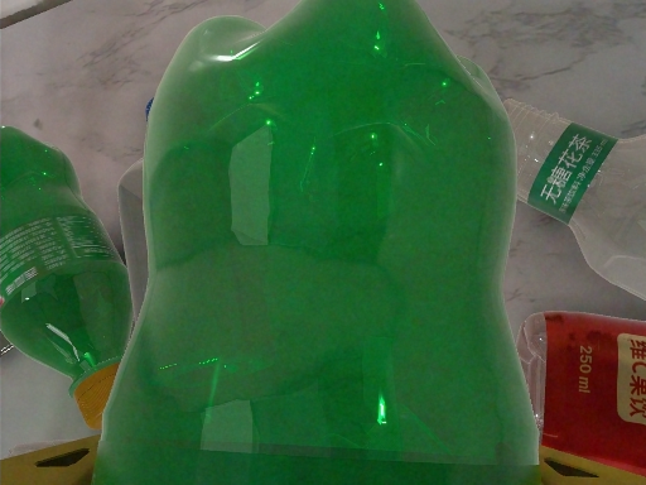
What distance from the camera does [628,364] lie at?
180 millimetres

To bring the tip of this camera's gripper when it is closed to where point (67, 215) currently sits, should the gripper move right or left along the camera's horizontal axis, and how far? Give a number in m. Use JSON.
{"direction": "left", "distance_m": 0.121}

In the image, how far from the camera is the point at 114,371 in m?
0.23

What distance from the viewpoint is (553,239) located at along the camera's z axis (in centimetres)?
24.6

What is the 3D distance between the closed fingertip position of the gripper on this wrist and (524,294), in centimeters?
17.5

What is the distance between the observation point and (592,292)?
23.6cm

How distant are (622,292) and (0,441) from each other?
31.5cm

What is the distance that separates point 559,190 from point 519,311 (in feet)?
0.20

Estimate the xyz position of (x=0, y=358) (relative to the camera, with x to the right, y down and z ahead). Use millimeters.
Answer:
(-179, 64, 295)

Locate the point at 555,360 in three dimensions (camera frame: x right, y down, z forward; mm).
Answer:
(80, 41, 183)

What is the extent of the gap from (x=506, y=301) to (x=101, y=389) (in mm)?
182

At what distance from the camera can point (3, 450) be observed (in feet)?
0.91

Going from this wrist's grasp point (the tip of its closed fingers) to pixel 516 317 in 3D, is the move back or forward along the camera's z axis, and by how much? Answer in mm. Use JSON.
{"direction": "forward", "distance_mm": 146}

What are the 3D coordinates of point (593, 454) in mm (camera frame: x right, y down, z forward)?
(90, 70, 176)

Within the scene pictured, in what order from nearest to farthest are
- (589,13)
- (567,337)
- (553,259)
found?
1. (567,337)
2. (553,259)
3. (589,13)

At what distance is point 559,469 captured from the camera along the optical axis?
77 millimetres

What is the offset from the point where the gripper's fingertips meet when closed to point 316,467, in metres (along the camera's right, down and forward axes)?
(0.000, -0.015, -0.043)

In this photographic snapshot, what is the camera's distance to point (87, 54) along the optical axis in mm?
350

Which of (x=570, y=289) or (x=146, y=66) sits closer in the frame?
(x=570, y=289)

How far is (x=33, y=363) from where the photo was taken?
289 mm

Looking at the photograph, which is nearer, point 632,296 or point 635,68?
point 632,296

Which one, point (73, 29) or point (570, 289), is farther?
point (73, 29)

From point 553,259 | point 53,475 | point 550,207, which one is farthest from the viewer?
point 553,259

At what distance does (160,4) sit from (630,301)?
0.32m

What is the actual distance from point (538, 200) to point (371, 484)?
0.19 metres

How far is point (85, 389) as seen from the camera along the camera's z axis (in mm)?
228

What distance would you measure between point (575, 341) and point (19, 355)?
27.8 cm
